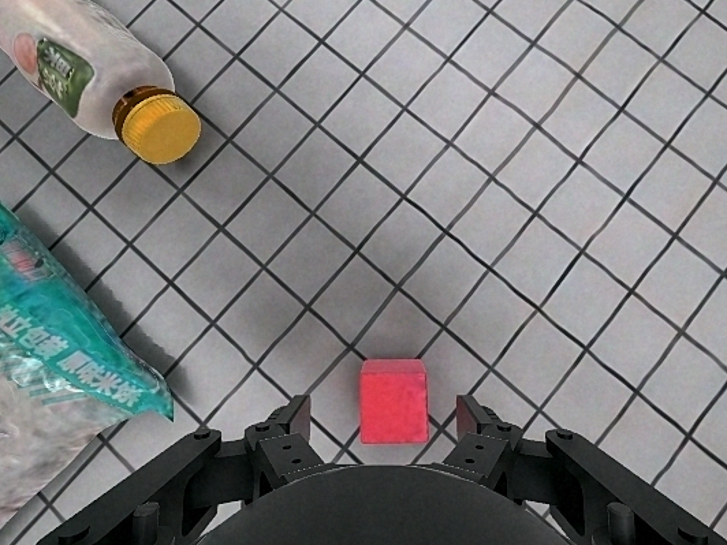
Input: Estimate how far from the lens the small pink cube at 399,392 is.
[1] 9.5 cm
[2] 19.2 cm
Output: 2
Input: How much further along its pointing direction must the tool tip go to reach the level of the surface at 697,194?
[1] 2.0 cm
[2] 5.6 cm
[3] 1.2 cm
[4] 3.4 cm
Output: 2
Input: Range to the surface at 659,276?
[1] 45.0 cm
[2] 23.4 cm
Output: 2
Input: how much left or right till im lined up with the small pink cube at 399,392
Output: 0.8 cm right.
Input: Give me the side offset to the surface at 697,194, measured from the fingertips.
[1] 20.6 cm right
[2] 20.6 cm left
Output: 1
Input: does the tool need to go right to center on the surface at 659,276
[1] Yes
[2] No
Output: 1
